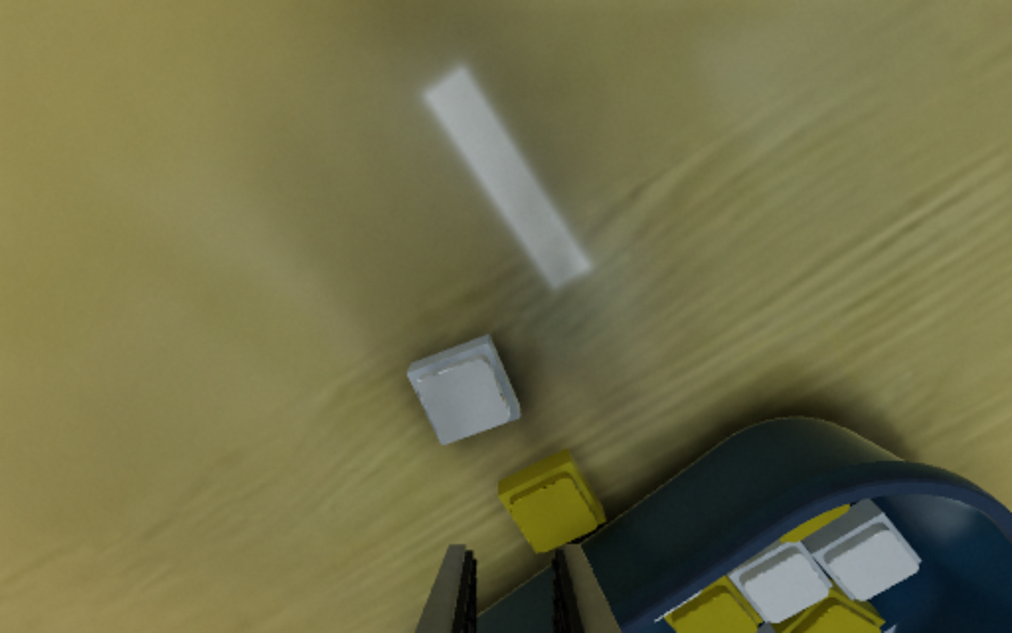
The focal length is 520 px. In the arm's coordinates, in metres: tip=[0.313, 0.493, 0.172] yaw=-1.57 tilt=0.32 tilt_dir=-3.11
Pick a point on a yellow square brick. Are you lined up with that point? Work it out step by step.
Yellow square brick: pixel (560, 493)
Where the gripper would land: (509, 438)
Gap right in the image ≈ 0.018 m
Gap up in the image ≈ -0.014 m
Image right, in the arm's axes = (cos(yaw), sin(yaw)) = (cos(-1.57), sin(-1.57)) = (0.001, -1.000)
Image up, in the arm's axes = (-sin(yaw), cos(yaw)) = (1.000, 0.001)
Move = gap right × image right + gap up × image up = 0.018 × (0.001, -1.000) + (-0.014) × (1.000, 0.001) = (-0.014, -0.018) m
Target = tip + move = (0.313, 0.493) + (-0.014, -0.018) = (0.299, 0.475) m
Distance to move = √((-0.014)² + (-0.018)²) = 0.023 m
Lined up (within 0.02 m)? 0.023 ≥ 0.02, so no
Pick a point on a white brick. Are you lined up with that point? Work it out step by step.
White brick: pixel (447, 384)
Where the gripper would land: (509, 438)
Gap right in the image ≈ -0.022 m
Gap up in the image ≈ 0.030 m
Image right, in the arm's axes = (cos(yaw), sin(yaw)) = (cos(-1.57), sin(-1.57)) = (0.001, -1.000)
Image up, in the arm's axes = (-sin(yaw), cos(yaw)) = (1.000, 0.001)
Move = gap right × image right + gap up × image up = -0.022 × (0.001, -1.000) + 0.030 × (1.000, 0.001) = (0.030, 0.022) m
Target = tip + move = (0.313, 0.493) + (0.030, 0.022) = (0.343, 0.515) m
Distance to move = √(0.030² + 0.022²) = 0.037 m
Lined up (within 0.02 m)? 0.037 ≥ 0.02, so no
